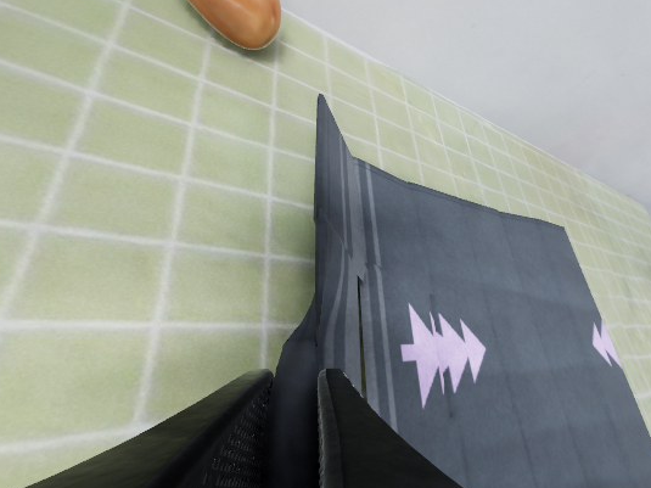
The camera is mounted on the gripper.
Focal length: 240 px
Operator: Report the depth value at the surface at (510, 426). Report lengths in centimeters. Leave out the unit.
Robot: 15.9
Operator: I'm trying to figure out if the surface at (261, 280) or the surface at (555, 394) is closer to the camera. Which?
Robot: surface at (261, 280)
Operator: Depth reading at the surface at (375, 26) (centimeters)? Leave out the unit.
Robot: 26.0
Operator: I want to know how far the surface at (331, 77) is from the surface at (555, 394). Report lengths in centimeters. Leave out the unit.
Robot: 33.7
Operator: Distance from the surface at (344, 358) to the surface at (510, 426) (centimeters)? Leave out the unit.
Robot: 15.7
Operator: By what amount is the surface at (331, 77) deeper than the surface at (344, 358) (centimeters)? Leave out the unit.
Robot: 13.6
